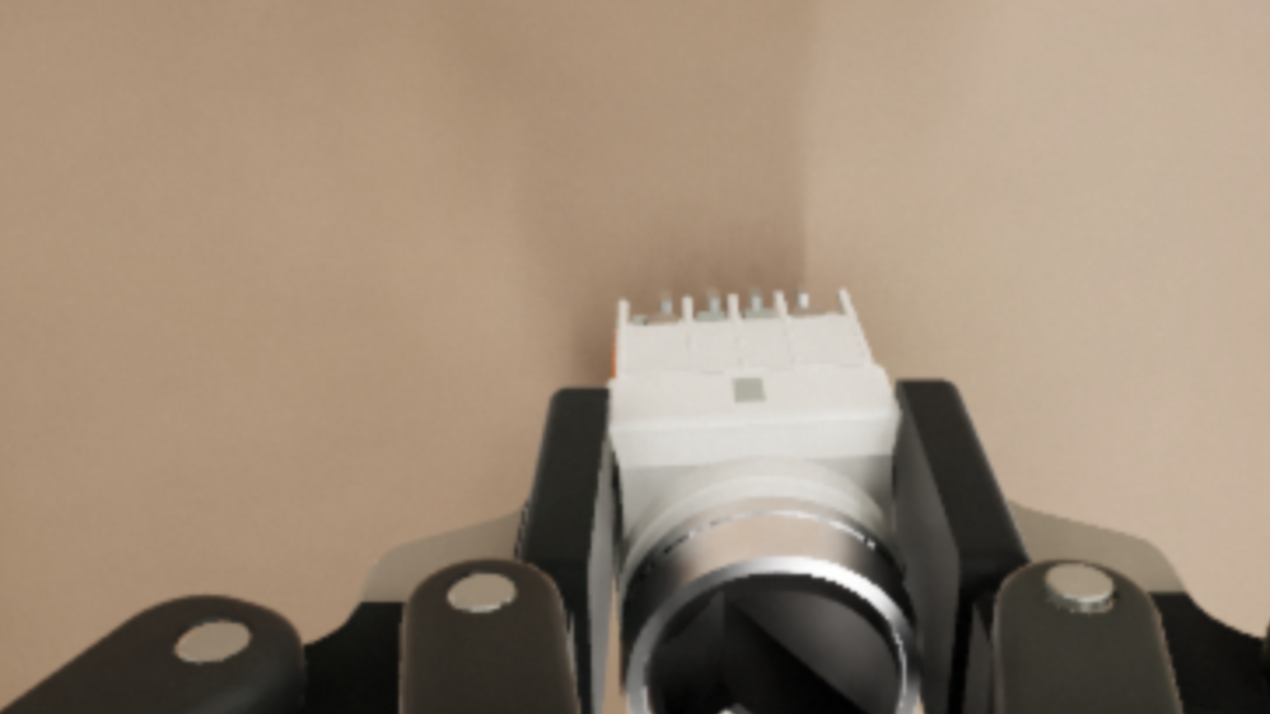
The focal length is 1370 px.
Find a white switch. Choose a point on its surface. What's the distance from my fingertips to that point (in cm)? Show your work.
Where the fingertips would meet: pixel (751, 465), depth ~ 14.8 cm
White switch: pixel (760, 663), depth ~ 11.7 cm
Forward = object depth - fingertip depth = 11.7 - 14.8 = -3.1 cm
Right of the fingertips ~ -0.1 cm
Down from the fingertips ~ 1.5 cm
Straight-line distance = sqrt(forward**2 + right**2 + down**2) = sqrt((-3.1)**2 + (-0.1)**2 + 1.5**2) = 3.4 cm
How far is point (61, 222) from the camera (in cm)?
18.9
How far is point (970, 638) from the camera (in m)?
0.112
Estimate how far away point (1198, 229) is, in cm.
18.4
